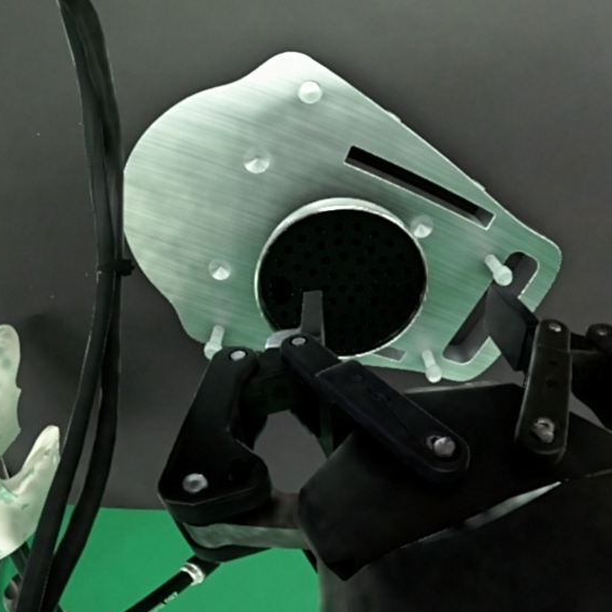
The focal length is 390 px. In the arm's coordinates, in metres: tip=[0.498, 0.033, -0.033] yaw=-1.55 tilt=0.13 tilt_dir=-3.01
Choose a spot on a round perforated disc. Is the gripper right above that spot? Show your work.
Round perforated disc: at (364, 296)
Where the gripper would land: (389, 259)
Offset right in the image ≈ -0.014 m
Offset up in the image ≈ -0.015 m
Image right, in the arm's axes = (cos(yaw), sin(yaw)) = (cos(-1.55), sin(-1.55)) = (0.021, -1.000)
Image up, in the arm's axes = (-sin(yaw), cos(yaw)) = (1.000, 0.021)
Move = offset right * image right + offset up * image up = -0.014 * (0.021, -1.000) + (-0.015) * (1.000, 0.021) = (-0.015, 0.014) m
Goal = tip + move = (0.498, 0.033) + (-0.015, 0.014) = (0.483, 0.047) m
Distance to move = sqrt((-0.015)^2 + 0.014^2) = 0.021 m
Lined up (within 0.02 m)? 0.021 >= 0.02, so no
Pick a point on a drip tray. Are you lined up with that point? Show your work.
Drip tray: at (306, 209)
Where the gripper would land: (389, 259)
Offset right in the image ≈ -0.040 m
Offset up in the image ≈ 0.034 m
Image right, in the arm's axes = (cos(yaw), sin(yaw)) = (cos(-1.55), sin(-1.55)) = (0.021, -1.000)
Image up, in the arm's axes = (-sin(yaw), cos(yaw)) = (1.000, 0.021)
Move = offset right * image right + offset up * image up = -0.040 * (0.021, -1.000) + 0.034 * (1.000, 0.021) = (0.033, 0.041) m
Goal = tip + move = (0.498, 0.033) + (0.033, 0.041) = (0.531, 0.074) m
Distance to move = sqrt(0.033^2 + 0.041^2) = 0.053 m
Lined up (within 0.02 m)? 0.053 >= 0.02, so no
